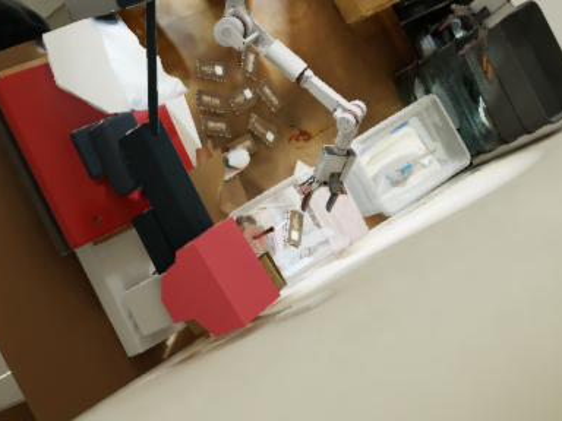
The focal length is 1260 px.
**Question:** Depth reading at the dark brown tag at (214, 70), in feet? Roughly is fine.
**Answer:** 11 feet.

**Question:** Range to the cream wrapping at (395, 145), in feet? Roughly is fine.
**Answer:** 12 feet.

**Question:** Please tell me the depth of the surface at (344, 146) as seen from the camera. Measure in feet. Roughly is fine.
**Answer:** 10 feet.

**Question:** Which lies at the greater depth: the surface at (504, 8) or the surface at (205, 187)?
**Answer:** The surface at (504, 8).

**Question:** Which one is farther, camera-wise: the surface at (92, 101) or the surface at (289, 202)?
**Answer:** The surface at (289, 202).

